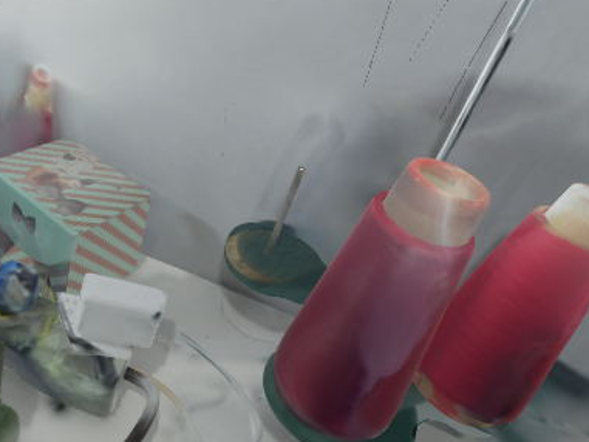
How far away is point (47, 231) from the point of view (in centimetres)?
41.0

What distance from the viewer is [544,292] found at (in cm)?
33.5

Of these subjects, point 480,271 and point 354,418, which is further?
point 480,271

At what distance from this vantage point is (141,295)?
14.78 inches

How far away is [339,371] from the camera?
0.306 meters

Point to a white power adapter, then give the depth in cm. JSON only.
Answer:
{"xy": [130, 308], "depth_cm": 36.3}

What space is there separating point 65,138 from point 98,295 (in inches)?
8.86

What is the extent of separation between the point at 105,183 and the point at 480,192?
0.331m

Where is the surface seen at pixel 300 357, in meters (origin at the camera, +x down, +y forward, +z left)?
(0.081, 0.322, 0.000)

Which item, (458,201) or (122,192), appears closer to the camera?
(458,201)

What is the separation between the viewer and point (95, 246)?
17.12 inches

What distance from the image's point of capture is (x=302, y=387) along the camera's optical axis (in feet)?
1.062

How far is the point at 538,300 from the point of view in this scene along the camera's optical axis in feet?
1.109

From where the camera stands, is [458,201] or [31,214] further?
[31,214]

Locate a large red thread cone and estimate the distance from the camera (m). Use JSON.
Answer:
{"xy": [532, 312], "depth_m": 0.342}

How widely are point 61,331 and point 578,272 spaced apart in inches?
14.03

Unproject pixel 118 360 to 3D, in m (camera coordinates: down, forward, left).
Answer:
(0.109, 0.394, 0.141)

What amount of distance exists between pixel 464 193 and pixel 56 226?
0.311 m

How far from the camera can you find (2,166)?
429 millimetres
